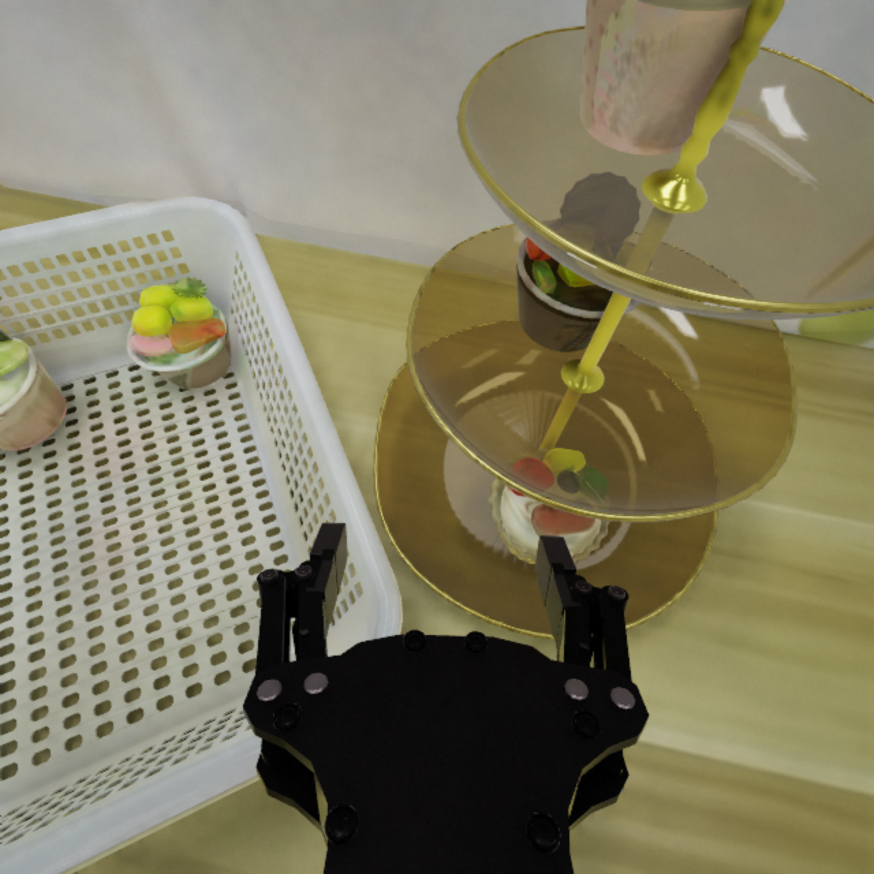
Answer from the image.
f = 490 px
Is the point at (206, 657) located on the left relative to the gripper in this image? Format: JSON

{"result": true}

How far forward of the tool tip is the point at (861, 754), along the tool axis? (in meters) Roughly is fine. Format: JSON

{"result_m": 0.03}

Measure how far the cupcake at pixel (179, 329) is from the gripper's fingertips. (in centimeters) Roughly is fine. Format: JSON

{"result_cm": 26}

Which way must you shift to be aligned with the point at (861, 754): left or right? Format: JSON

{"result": "right"}

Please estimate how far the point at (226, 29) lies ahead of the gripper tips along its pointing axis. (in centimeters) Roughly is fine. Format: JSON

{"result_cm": 25}

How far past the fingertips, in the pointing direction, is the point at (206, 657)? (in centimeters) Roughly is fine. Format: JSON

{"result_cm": 5}

